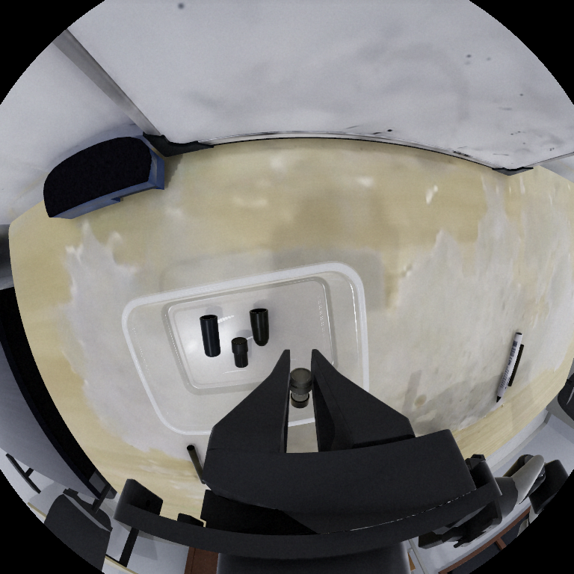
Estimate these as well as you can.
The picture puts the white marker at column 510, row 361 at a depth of 226 millimetres.
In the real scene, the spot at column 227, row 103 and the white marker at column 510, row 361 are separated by 452 millimetres, point to point.
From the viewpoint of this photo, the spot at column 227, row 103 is 112 millimetres away.
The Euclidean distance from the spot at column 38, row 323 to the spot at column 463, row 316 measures 519 millimetres.
